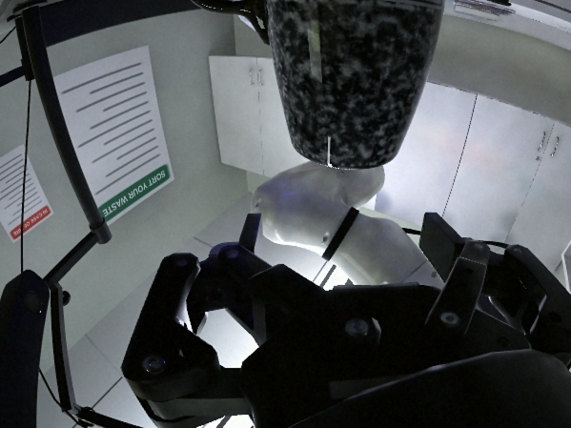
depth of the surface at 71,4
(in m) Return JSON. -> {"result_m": 0.405}
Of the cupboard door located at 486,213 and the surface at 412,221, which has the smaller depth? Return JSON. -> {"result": "cupboard door located at 486,213"}
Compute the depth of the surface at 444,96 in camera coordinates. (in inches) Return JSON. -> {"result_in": 53.1}
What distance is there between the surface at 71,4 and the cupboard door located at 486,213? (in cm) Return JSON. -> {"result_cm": 202.1}
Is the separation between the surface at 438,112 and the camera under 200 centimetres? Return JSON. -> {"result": true}
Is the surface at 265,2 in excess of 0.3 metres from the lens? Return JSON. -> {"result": false}
